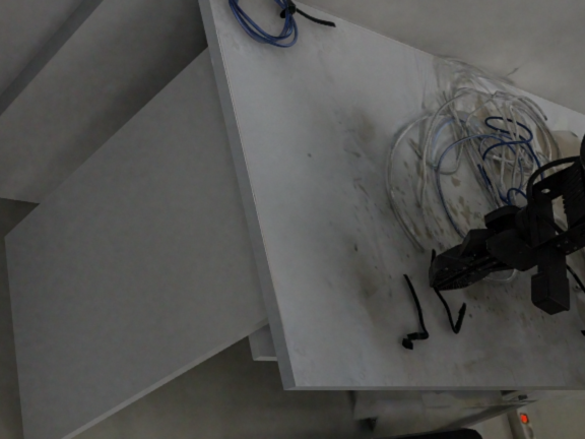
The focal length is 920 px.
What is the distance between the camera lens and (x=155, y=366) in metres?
1.319

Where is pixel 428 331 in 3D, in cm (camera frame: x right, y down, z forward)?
(18.4, 15.2, 124.6)

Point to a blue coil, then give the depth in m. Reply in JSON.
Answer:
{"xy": [286, 13], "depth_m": 1.333}

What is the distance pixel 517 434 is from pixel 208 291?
1.529 metres

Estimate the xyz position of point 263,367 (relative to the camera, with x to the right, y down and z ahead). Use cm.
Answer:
(-6.3, 32.3, 201.4)

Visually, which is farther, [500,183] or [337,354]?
[500,183]

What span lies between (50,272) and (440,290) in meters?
0.690

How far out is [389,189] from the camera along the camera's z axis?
4.392 feet

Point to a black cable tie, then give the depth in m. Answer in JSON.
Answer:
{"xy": [426, 335], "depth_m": 1.219}

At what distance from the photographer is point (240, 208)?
1224 mm

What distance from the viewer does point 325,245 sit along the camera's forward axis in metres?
1.183

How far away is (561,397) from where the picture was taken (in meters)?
1.891

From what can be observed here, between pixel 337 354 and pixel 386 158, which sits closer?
pixel 337 354

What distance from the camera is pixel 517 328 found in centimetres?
140.1

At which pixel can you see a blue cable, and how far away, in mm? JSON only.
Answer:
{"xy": [496, 133], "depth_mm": 1588}

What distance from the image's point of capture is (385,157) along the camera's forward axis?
1.370 m

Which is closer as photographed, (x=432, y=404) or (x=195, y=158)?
(x=195, y=158)

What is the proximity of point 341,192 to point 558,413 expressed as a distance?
1742 mm

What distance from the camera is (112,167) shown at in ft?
4.843

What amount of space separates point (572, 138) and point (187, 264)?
94.6 centimetres
